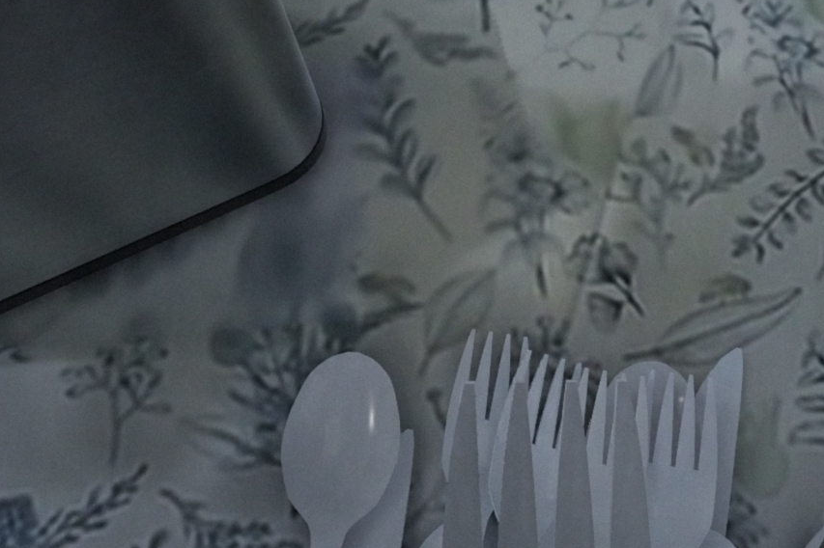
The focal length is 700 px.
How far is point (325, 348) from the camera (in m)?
0.213
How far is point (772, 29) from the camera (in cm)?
26.2
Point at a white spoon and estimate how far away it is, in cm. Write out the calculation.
Pixel: (361, 424)
Endpoints: (282, 469), (394, 469)
Size in pixels = 394 − 282 = 112 px
Actual size ≈ 3.1 cm
Distance from the camera = focal length × actual size ÷ size in pixels = 700 × 3.1 ÷ 112 = 19.4 cm
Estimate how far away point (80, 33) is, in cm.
13.7
